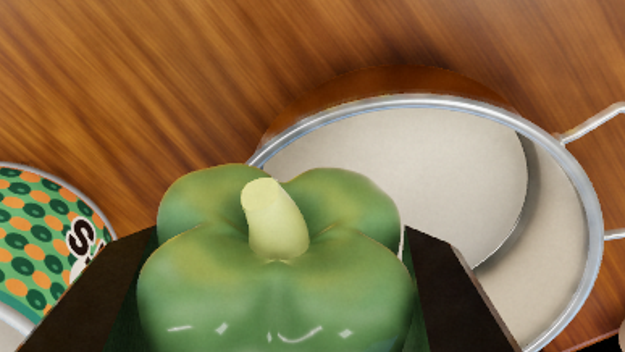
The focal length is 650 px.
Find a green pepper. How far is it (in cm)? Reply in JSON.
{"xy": [247, 273], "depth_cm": 9.5}
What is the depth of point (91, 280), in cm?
9.9
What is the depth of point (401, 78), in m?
0.16
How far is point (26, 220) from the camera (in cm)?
17.4
